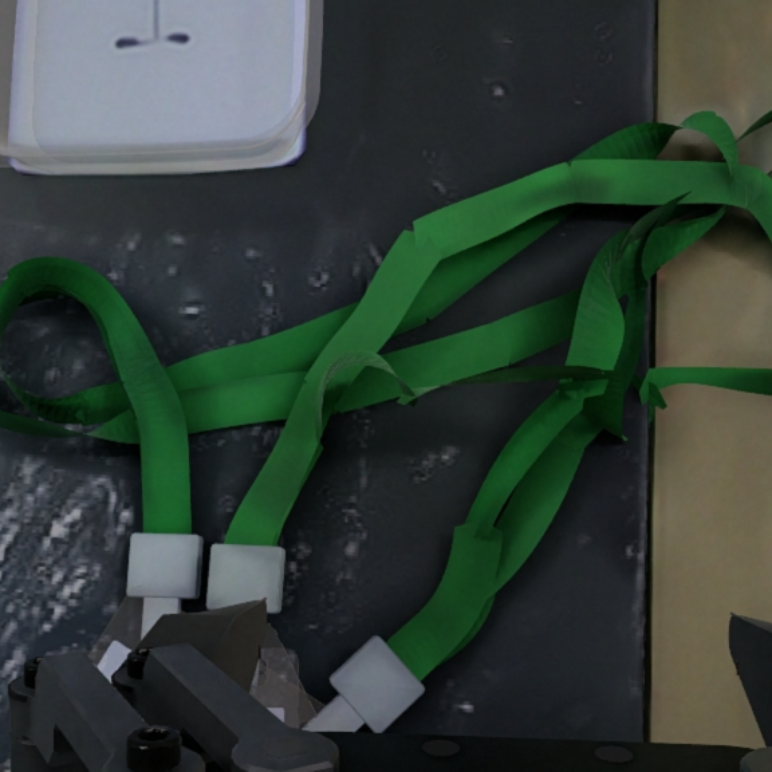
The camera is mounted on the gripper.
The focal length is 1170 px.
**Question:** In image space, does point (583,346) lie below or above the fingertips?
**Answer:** Above

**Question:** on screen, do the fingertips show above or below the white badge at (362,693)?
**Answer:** Above

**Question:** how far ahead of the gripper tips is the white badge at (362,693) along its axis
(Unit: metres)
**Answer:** Approx. 0.092 m

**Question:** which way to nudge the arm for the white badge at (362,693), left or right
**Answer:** Left

